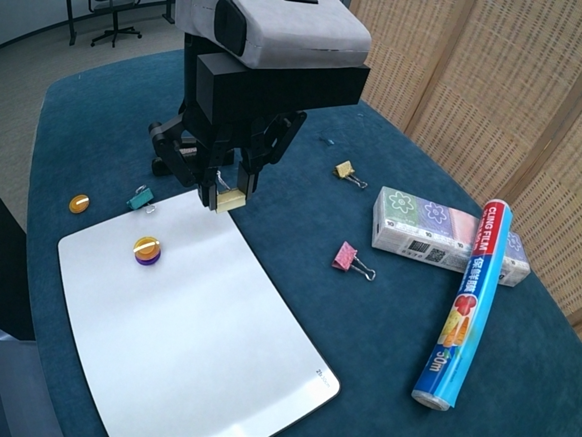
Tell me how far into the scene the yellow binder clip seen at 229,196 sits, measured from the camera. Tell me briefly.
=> 28.5 centimetres or so.
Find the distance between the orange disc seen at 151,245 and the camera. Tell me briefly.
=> 28.8 centimetres, roughly.
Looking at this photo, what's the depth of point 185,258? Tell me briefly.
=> I'd estimate 30.2 centimetres.
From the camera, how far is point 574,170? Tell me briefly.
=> It's about 53.8 centimetres away.
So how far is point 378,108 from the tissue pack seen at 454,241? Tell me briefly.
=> Around 100.6 centimetres.
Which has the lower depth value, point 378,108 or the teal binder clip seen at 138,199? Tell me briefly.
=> I'd say the teal binder clip seen at 138,199.
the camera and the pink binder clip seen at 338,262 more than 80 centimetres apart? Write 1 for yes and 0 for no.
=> 0
